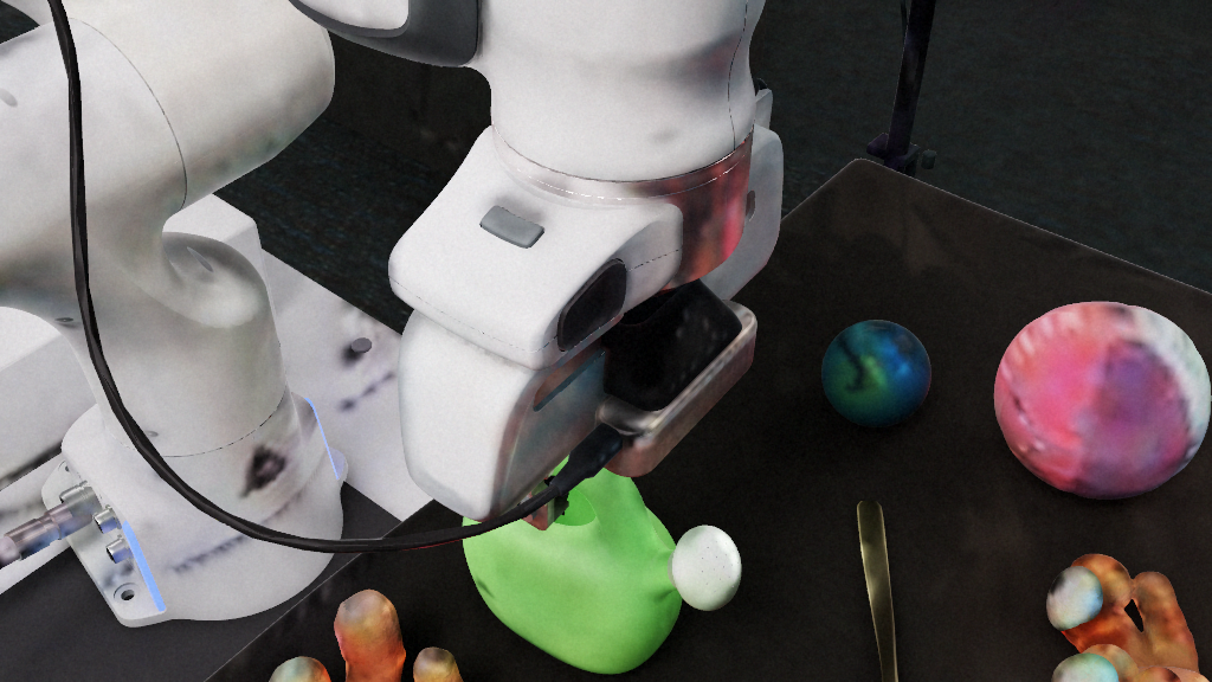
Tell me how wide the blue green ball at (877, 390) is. 62 millimetres
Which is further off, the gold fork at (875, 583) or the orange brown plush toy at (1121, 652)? the gold fork
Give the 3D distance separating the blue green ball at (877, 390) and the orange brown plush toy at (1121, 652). 197 millimetres
